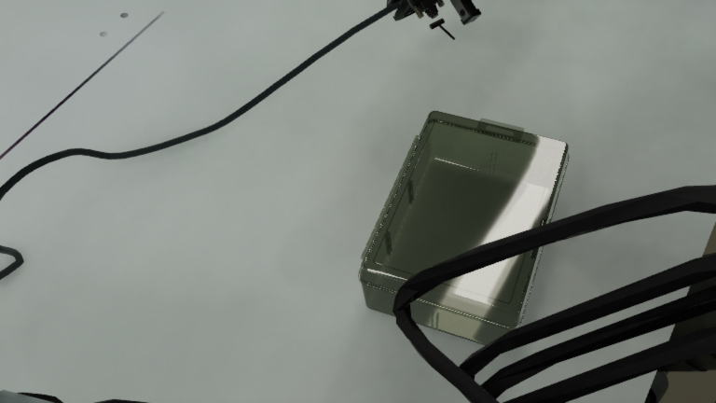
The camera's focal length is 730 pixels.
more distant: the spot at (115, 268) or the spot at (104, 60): the spot at (104, 60)
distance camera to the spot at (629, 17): 0.730 m
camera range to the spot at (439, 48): 0.719 m
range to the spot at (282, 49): 0.730 m
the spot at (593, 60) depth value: 0.697 m
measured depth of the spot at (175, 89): 0.706 m
